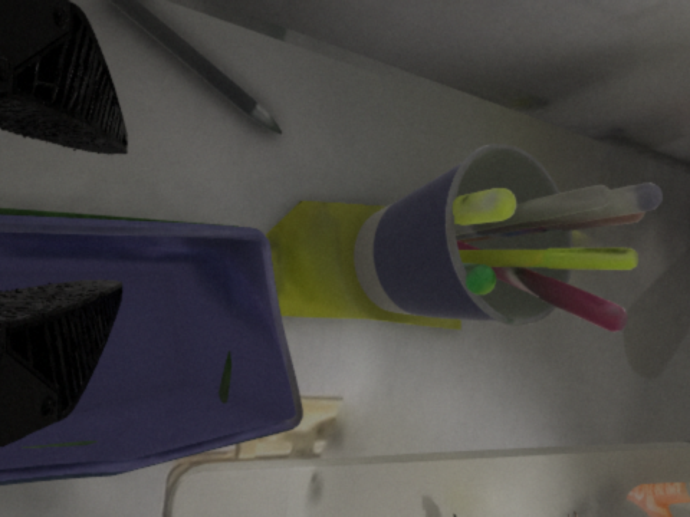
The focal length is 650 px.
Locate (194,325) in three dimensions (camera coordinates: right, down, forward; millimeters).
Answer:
(-69, 31, 301)

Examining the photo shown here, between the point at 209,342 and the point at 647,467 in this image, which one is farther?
the point at 647,467

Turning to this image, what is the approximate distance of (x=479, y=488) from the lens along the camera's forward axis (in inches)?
16.10

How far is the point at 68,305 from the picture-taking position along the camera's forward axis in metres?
0.154

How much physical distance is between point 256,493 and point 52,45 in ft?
0.820

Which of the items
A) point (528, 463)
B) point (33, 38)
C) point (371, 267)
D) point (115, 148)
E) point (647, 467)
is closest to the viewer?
point (33, 38)

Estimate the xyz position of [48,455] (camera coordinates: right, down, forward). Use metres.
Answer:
(-0.108, 0.072, 0.239)

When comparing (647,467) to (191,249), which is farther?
(647,467)

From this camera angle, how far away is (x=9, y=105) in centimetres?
13.6

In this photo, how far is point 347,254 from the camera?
368 mm

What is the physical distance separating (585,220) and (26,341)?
0.794 ft

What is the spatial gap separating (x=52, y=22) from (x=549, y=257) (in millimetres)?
233

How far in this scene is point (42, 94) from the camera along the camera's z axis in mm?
142

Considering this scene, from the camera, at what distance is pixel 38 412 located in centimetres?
14.3

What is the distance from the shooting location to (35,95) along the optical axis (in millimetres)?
142

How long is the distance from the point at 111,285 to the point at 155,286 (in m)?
0.121

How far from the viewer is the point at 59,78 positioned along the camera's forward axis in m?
0.144
